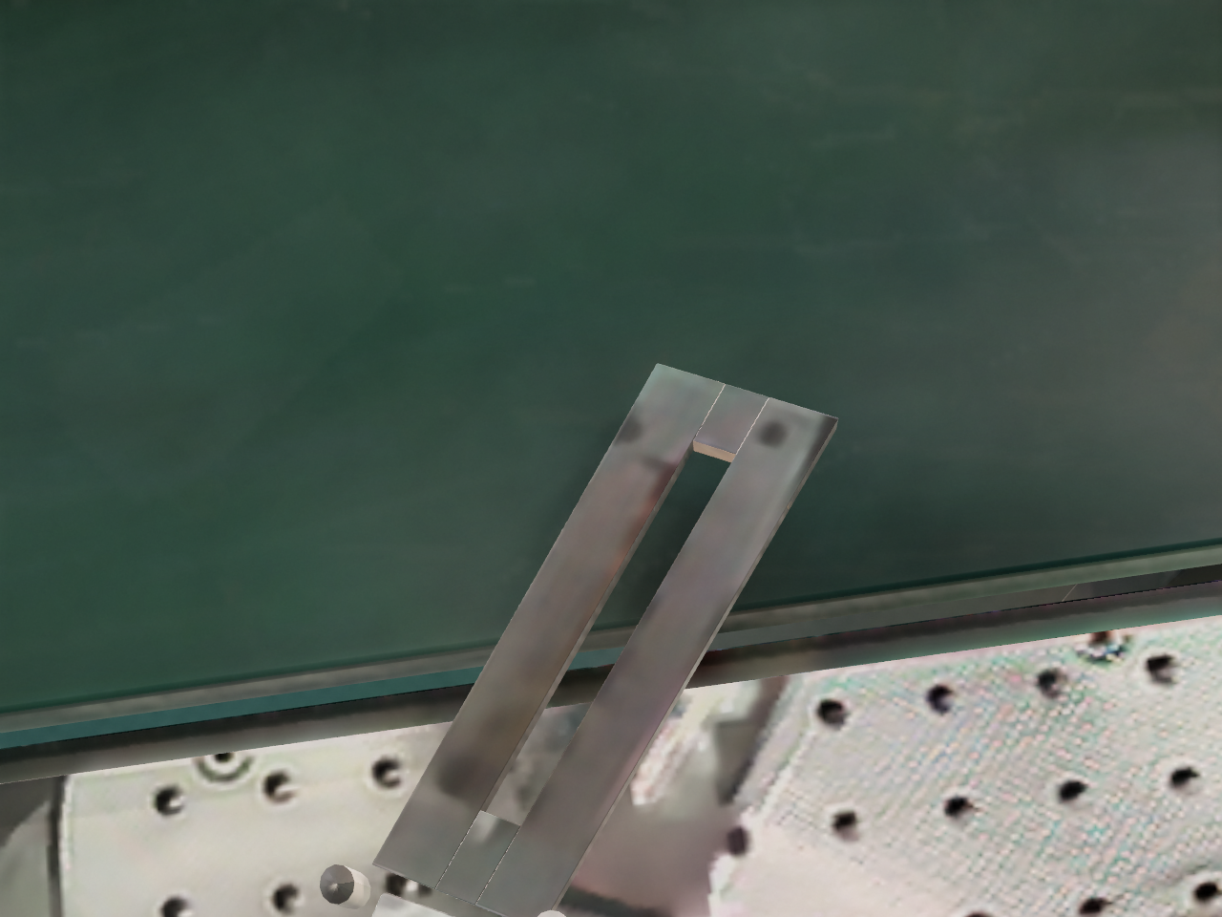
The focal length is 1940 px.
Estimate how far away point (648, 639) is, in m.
0.401
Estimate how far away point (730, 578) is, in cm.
40.3
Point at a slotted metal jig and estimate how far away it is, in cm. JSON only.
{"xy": [768, 481], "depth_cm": 40.8}
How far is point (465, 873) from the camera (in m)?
0.391
